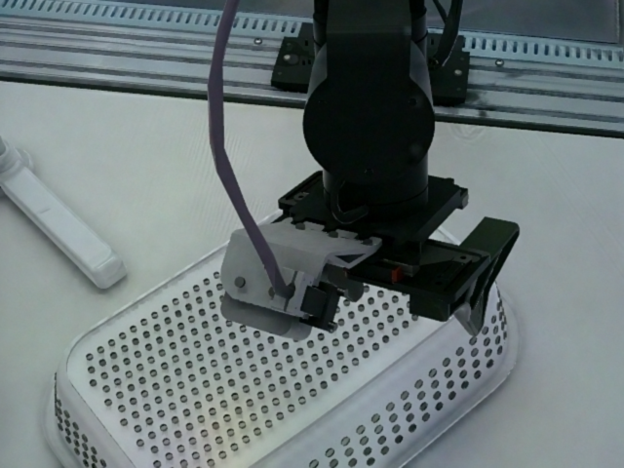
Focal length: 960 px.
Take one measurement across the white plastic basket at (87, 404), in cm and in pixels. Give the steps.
True size ≈ 36.1 cm
Edges: (63, 353), (518, 353)
Size in pixels = 518 - 63 = 455 px
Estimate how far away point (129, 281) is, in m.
0.86
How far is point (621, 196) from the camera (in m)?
0.89
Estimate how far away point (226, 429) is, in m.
0.67
